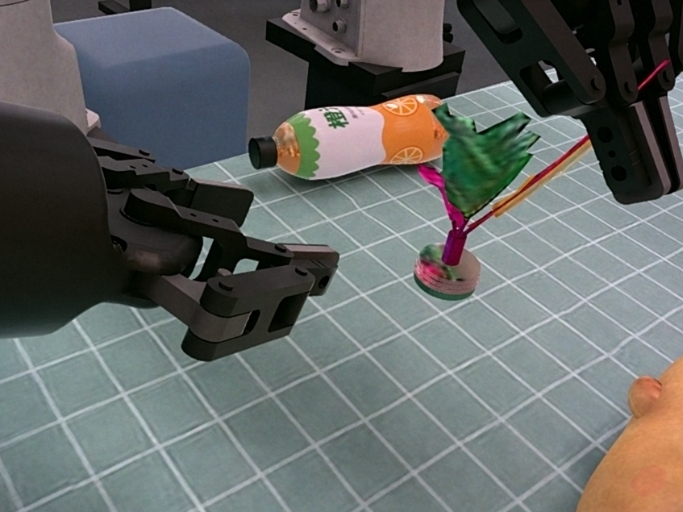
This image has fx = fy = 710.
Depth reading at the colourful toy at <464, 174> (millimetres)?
Around 322 mm.
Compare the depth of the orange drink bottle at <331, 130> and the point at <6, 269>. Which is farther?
The orange drink bottle at <331, 130>.
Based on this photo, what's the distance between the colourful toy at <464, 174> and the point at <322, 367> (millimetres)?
Around 202 mm.
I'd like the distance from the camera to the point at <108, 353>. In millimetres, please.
Around 462 mm.
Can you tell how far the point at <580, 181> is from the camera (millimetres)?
Around 732 mm.
